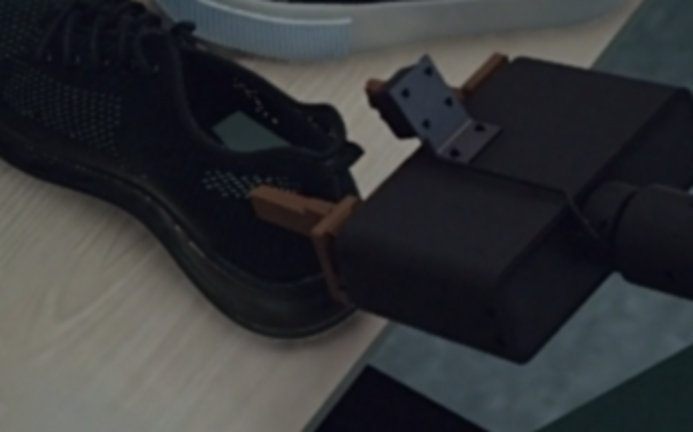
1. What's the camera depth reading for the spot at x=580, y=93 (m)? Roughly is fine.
1.3
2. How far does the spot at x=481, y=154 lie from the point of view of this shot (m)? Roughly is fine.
1.3
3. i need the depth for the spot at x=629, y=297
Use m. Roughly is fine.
2.5
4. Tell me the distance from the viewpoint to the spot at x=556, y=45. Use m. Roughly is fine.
1.6
